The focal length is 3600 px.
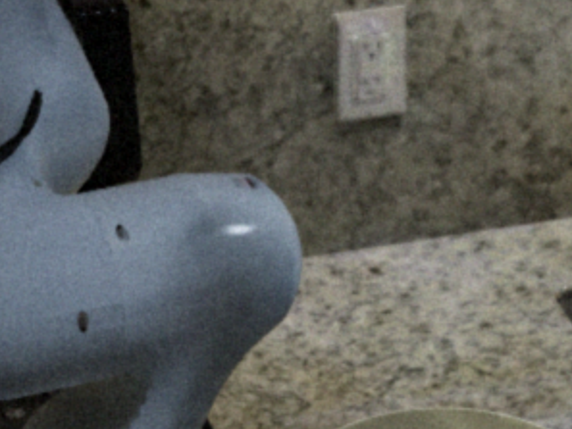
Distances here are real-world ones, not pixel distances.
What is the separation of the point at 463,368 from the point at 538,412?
9.9 centimetres

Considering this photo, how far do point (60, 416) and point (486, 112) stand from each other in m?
1.371

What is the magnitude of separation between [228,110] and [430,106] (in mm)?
204

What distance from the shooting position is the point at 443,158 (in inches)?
138.05

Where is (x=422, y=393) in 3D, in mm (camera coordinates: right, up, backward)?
(126, -165, -3310)

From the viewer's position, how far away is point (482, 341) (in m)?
3.386

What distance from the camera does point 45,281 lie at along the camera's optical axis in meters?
2.072

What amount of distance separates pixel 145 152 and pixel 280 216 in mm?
1281

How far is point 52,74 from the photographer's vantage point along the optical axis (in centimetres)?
217.6

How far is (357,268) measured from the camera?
3.499 meters

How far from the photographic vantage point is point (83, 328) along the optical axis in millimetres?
2090

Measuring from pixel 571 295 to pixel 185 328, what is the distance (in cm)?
140.6

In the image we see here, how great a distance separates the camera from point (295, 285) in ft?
7.030

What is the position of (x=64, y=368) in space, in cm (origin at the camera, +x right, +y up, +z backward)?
(-12.9, -9.0, -209.2)

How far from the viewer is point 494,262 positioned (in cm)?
350.9

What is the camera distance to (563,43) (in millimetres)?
3479

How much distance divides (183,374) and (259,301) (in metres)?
0.062

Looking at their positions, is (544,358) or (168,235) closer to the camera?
(168,235)

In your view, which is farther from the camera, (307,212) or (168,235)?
(307,212)

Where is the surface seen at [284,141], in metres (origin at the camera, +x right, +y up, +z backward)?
(-0.002, 0.070, -3.445)
